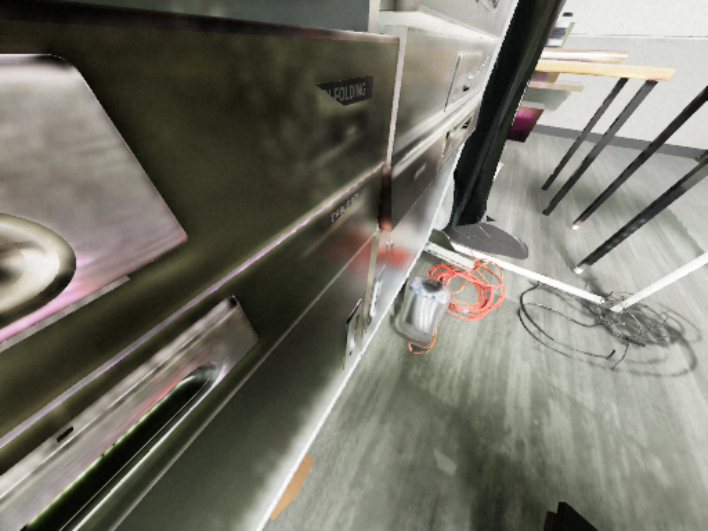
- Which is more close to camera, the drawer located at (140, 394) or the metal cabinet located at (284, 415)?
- The drawer.
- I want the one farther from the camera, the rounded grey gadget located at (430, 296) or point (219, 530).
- The rounded grey gadget located at (430, 296).
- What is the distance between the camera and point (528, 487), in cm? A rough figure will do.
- About 54 cm.
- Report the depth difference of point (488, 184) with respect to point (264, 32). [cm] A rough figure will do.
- About 81 cm.
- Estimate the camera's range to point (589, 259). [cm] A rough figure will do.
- About 100 cm.
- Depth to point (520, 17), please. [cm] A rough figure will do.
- About 63 cm.
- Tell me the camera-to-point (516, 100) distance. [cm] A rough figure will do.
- About 74 cm.
